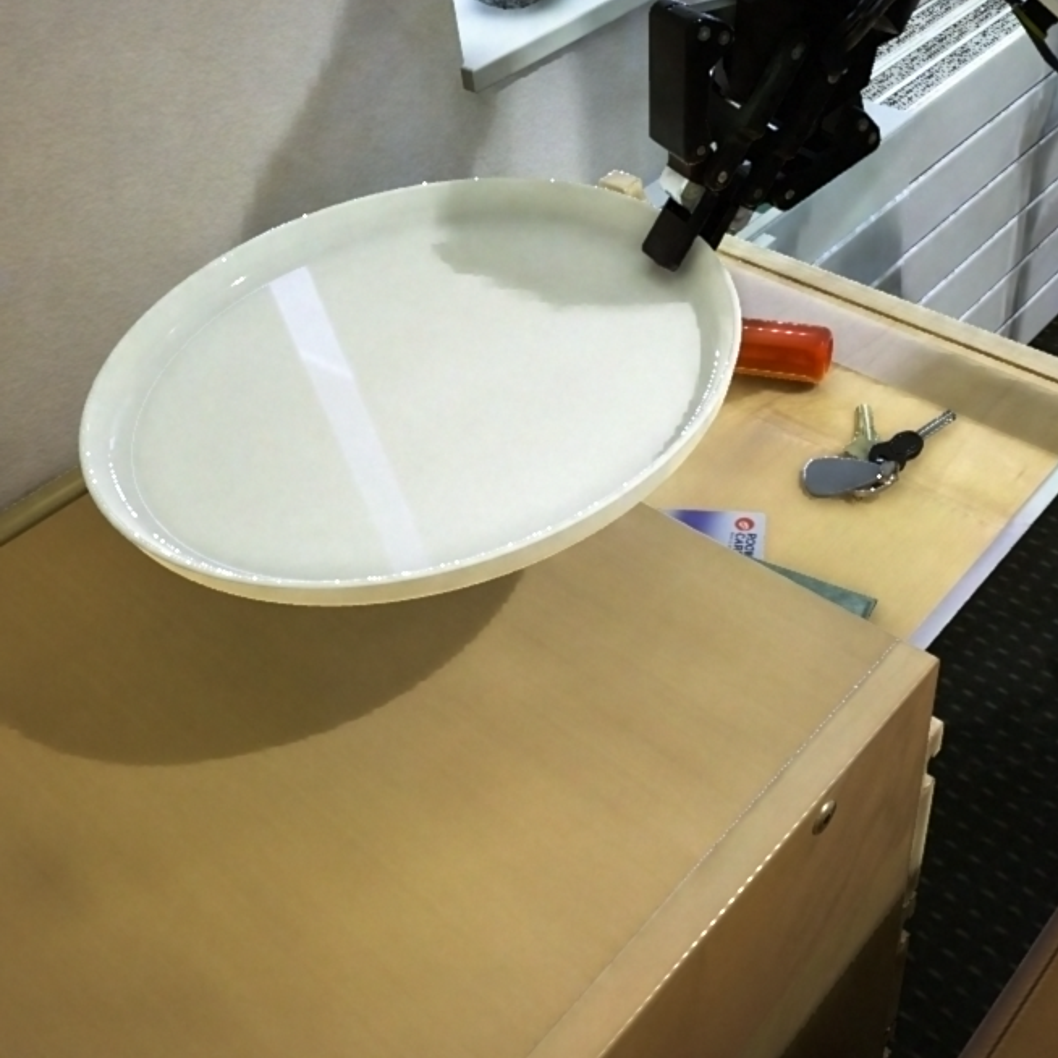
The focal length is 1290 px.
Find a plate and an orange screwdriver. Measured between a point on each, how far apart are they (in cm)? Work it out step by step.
Plate: pixel (416, 314), depth ≈ 55.7 cm
Orange screwdriver: pixel (799, 358), depth ≈ 68.3 cm
Gap in the image plane ≈ 18.3 cm
Depth gap = 68.3 − 55.7 = 12.6 cm
Distance = √(gap in the image plane² + depth gap²) = √(18.3² + 12.6²) = 22.2 cm
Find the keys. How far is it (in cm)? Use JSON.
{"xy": [877, 468], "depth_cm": 63.5}
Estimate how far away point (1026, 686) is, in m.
1.392
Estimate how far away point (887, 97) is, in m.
1.136
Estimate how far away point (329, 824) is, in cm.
47.1
